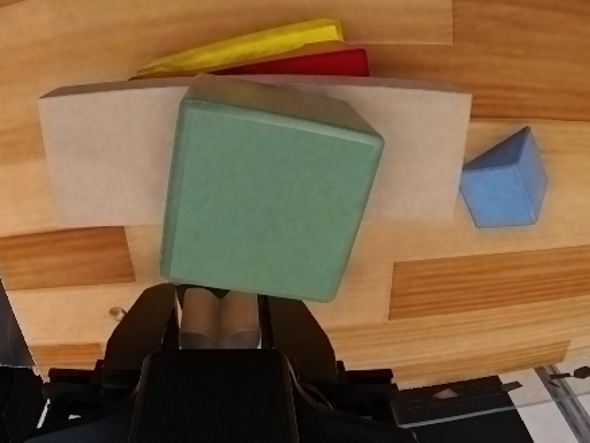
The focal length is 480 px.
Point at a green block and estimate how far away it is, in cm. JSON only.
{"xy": [287, 236], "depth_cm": 6.9}
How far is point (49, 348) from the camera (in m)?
0.22
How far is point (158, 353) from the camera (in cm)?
9.2
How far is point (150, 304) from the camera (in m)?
0.14
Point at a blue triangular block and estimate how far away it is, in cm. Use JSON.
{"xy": [519, 183], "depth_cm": 15.1}
